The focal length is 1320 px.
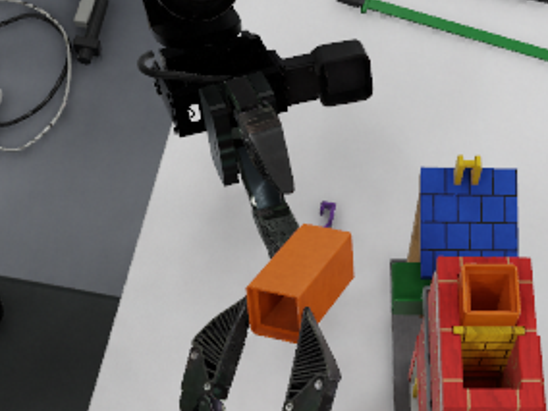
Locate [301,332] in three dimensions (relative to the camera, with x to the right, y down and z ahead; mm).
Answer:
(19, 87, 897)

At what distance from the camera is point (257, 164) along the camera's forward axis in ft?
3.261

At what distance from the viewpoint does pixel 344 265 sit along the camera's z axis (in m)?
0.957

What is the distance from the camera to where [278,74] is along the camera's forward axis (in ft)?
3.722

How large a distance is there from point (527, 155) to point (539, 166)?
18 millimetres

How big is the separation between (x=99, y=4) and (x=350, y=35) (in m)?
1.053

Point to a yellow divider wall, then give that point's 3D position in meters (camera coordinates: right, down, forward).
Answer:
[481, 344], at (0.155, 0.104, 0.974)

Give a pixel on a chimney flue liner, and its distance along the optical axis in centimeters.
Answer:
(305, 259), 93.4 centimeters

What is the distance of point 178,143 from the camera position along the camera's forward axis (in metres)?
1.345

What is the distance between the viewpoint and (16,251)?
2.164 meters

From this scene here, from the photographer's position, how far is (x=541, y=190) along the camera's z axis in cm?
131.7

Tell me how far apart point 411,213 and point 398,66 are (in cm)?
17.7

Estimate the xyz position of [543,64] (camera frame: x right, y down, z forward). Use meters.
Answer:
(0.286, -0.151, 1.392)

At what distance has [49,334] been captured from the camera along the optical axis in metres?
1.752

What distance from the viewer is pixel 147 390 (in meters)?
1.214
